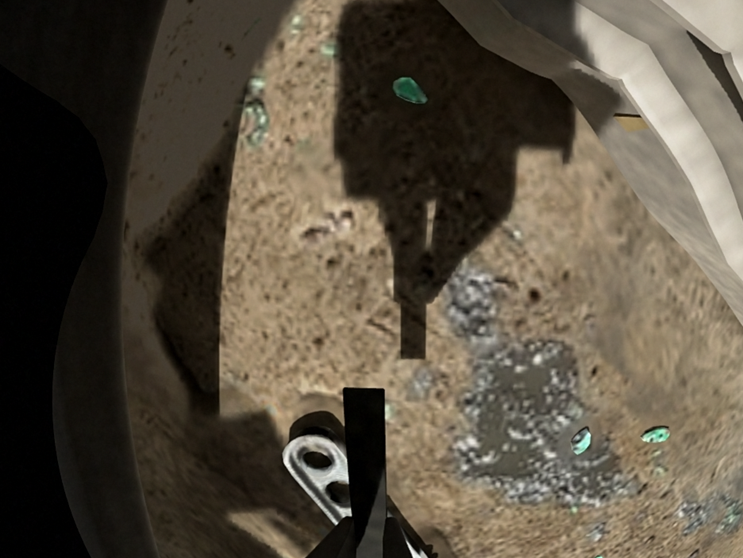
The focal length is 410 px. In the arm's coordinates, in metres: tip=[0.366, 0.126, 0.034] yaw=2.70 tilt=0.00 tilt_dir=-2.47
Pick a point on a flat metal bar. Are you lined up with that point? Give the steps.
Flat metal bar: at (305, 472)
Where the gripper would land: (382, 425)
Gap right in the picture ≈ -0.035 m
Gap up in the picture ≈ -0.023 m
Picture right, in the arm's axes = (cos(yaw), sin(yaw)) = (cos(2.70), sin(2.70)) = (-0.904, 0.427)
Picture up, in the arm's axes = (-sin(yaw), cos(yaw)) = (-0.427, -0.904)
Move = gap right × picture right + gap up × picture up = -0.035 × (-0.904, 0.427) + (-0.023) × (-0.427, -0.904) = (0.041, 0.006) m
New position = tip + move = (0.366, 0.126) + (0.041, 0.006) = (0.407, 0.132) m
Distance to move = √(0.041² + 0.006²) = 0.041 m
Lined up (within 0.02 m)? 0.041 ≥ 0.02, so no
